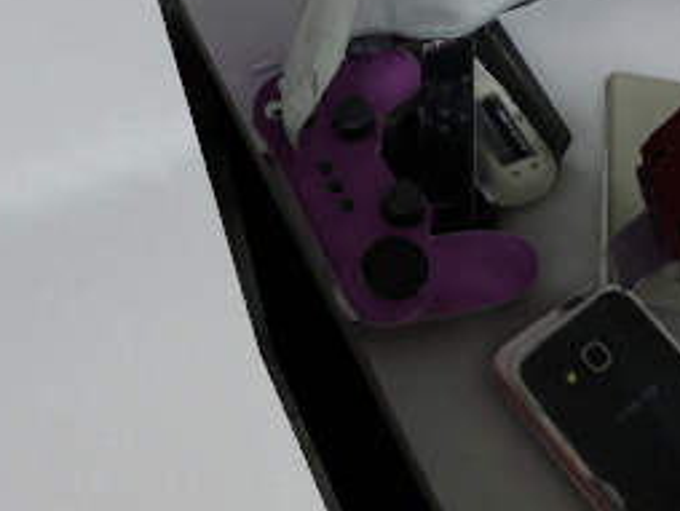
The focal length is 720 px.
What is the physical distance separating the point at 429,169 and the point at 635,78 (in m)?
0.157

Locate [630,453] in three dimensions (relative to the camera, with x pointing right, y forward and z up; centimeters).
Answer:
(12.4, 30.6, -8.4)

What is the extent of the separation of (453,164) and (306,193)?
0.269 feet

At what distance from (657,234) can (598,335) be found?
0.310ft

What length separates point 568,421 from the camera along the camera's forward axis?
1.020ft

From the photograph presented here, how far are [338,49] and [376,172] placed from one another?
10.0cm

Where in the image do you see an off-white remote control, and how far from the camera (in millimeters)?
(504, 172), 381 millimeters

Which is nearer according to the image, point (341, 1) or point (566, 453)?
point (341, 1)

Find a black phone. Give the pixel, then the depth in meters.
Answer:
(611, 410), 0.313 meters

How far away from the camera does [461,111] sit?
38.3 centimetres

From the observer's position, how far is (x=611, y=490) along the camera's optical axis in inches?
11.86

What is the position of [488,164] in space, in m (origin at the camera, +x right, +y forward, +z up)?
(0.081, 0.383, 0.049)

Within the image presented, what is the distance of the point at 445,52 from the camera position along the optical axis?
400mm

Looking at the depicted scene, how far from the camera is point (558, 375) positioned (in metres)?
0.319

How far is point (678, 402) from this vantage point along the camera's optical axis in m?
0.314

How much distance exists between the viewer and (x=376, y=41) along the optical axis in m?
0.379

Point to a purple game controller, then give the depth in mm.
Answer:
(424,276), 324 mm

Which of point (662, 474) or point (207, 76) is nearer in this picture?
point (662, 474)

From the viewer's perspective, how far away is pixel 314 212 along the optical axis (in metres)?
0.343

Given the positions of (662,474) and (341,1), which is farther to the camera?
(662,474)
